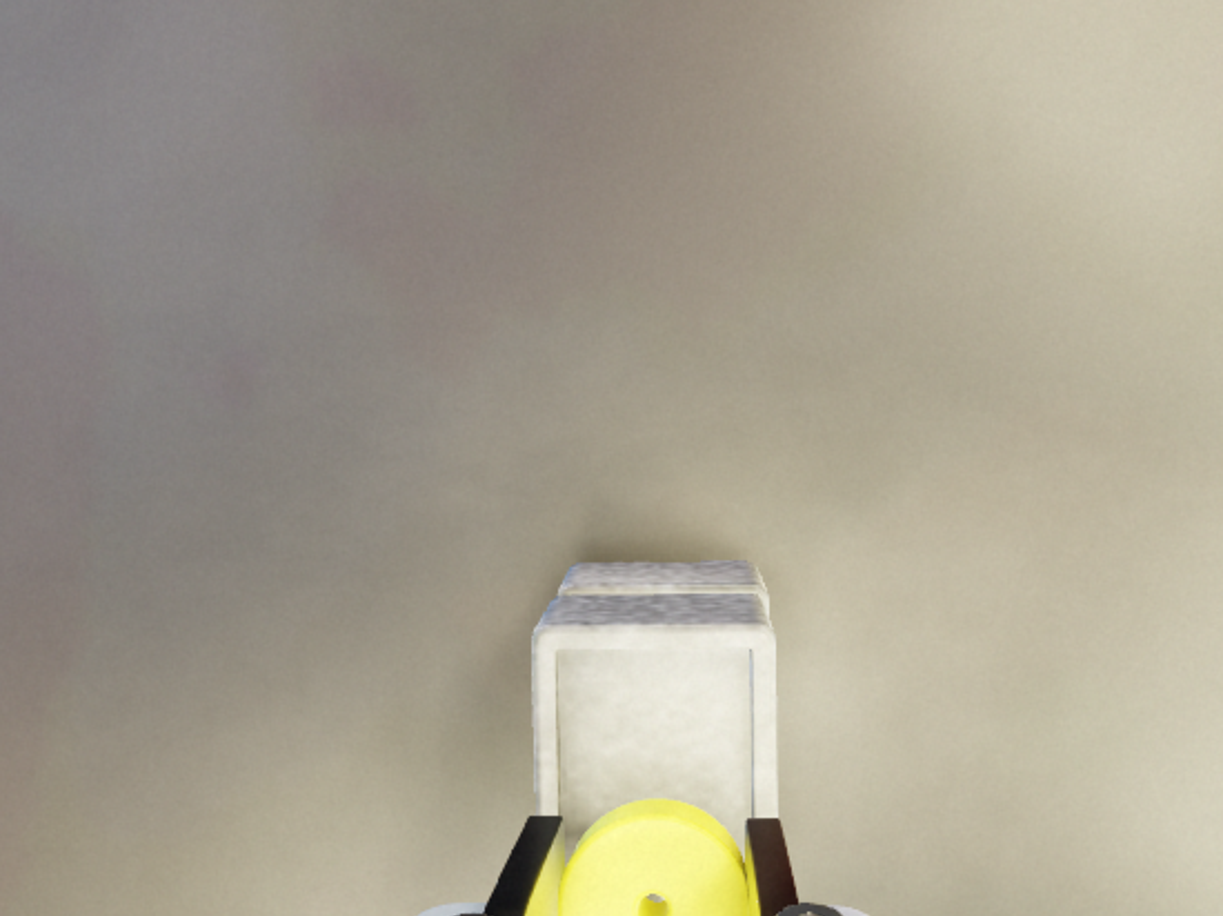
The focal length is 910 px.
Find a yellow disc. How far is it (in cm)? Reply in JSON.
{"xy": [608, 881], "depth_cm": 16.7}
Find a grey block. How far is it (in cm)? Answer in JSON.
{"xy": [643, 583], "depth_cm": 21.5}
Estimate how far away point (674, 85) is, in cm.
23.5
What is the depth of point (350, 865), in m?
0.25
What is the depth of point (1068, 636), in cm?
24.3
